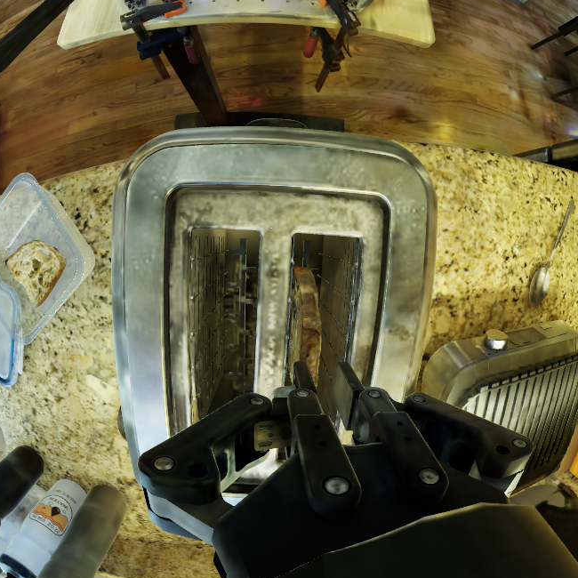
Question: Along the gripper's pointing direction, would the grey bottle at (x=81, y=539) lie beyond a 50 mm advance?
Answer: Yep

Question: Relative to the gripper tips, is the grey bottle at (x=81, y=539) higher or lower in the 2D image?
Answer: Lower

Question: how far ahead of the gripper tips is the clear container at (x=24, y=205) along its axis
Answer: Approximately 168 mm

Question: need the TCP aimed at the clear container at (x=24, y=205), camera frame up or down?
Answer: Up

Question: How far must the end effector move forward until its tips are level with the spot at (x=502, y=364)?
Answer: Approximately 116 mm

